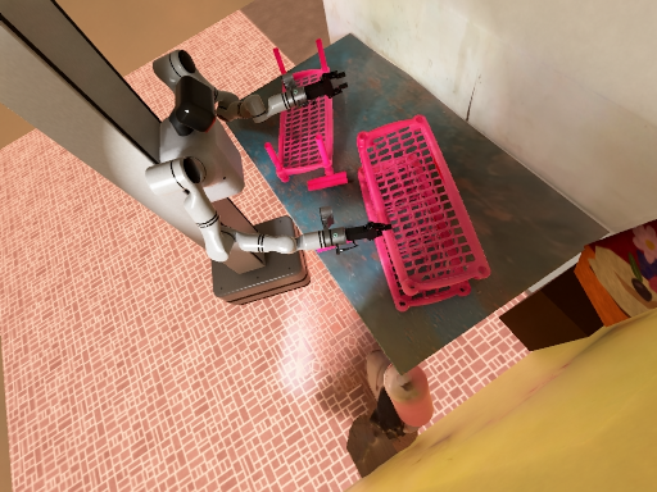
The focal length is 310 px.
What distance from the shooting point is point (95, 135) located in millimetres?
800

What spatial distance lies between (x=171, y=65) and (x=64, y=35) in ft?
0.99

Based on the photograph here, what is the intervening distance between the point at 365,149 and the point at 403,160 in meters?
0.23

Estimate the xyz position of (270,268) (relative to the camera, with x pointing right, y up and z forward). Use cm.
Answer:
(-32.4, -12.5, 173.2)

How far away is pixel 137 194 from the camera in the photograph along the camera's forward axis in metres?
1.02

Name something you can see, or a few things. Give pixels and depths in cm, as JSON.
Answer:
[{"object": "pink grid shelf", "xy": [477, 254], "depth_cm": 88.2}, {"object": "salmon-pink container", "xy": [408, 390], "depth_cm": 116.5}]

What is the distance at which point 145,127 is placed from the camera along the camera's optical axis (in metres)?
0.94

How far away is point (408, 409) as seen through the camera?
1195 mm

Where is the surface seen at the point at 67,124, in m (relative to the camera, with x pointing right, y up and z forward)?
(-0.635, 0.295, 0.759)

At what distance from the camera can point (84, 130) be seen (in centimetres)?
78.0

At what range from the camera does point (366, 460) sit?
1.44 metres

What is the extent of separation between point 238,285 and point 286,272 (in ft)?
0.93

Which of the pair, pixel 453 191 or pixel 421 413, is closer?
pixel 453 191

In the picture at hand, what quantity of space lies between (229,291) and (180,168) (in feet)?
3.48

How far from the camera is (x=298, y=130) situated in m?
1.43

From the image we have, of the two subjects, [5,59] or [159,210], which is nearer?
[5,59]

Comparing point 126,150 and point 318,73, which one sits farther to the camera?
point 318,73

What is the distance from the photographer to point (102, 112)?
764 mm
